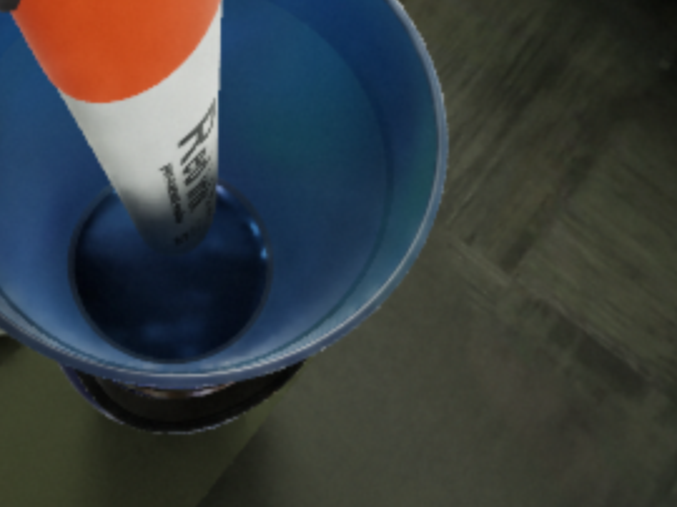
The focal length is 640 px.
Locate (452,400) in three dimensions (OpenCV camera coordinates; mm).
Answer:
(189, 272, 1235)

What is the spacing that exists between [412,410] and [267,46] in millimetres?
1142

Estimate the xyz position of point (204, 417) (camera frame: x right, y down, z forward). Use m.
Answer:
(-0.040, 0.048, 0.178)

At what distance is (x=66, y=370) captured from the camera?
19.4 cm

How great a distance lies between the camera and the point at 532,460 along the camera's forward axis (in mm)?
1247

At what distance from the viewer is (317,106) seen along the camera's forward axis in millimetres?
126

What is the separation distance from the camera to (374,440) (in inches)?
46.22

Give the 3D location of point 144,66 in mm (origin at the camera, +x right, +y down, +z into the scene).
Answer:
(-18, -17, 55)

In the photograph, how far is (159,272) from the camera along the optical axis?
0.518ft

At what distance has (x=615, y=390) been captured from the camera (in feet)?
4.361

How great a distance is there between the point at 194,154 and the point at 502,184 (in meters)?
1.345

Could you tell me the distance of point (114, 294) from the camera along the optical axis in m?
0.153

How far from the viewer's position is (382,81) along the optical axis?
0.355 feet

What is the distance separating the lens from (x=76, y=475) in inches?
13.63
